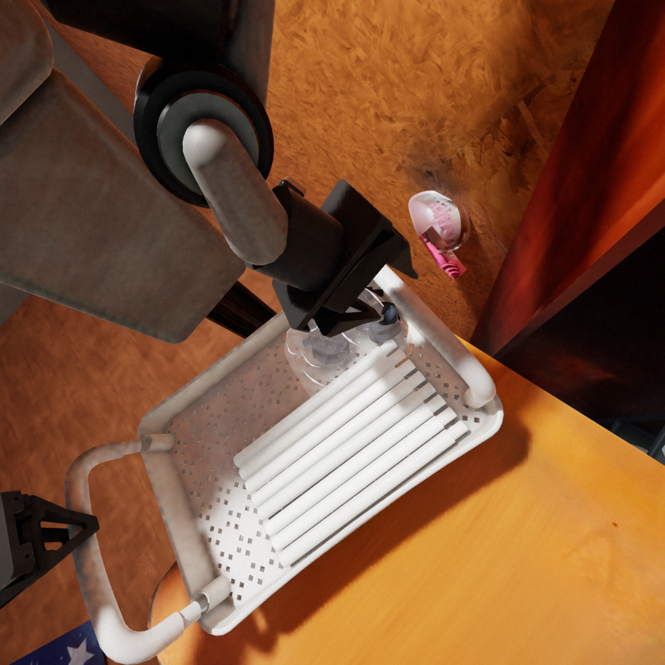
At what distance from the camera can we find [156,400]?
1487 mm

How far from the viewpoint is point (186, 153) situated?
12.4 centimetres

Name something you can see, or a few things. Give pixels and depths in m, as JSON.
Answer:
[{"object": "pale curved tube", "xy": [481, 395], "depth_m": 0.292}, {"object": "white pole", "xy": [323, 509], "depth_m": 0.358}]

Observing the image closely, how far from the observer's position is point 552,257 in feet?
1.169

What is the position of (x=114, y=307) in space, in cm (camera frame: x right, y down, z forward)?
(-24.1, -2.8, 33.9)

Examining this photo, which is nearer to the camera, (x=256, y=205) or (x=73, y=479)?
(x=256, y=205)

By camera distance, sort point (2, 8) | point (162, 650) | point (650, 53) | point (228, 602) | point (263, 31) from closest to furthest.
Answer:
point (263, 31) < point (2, 8) < point (650, 53) < point (162, 650) < point (228, 602)

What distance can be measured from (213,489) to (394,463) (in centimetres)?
25.0

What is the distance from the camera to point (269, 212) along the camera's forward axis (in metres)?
0.158

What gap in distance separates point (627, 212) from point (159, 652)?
55.3 cm

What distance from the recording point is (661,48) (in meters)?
0.184

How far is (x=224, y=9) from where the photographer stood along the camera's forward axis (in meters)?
0.106

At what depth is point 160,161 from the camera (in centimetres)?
13.2

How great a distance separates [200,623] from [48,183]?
17.85 inches

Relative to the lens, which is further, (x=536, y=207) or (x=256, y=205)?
(x=536, y=207)

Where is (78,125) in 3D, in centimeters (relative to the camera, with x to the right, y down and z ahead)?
(-19.6, -16.0, 23.7)

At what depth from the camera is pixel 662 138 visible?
7.77 inches

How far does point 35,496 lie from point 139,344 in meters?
1.557
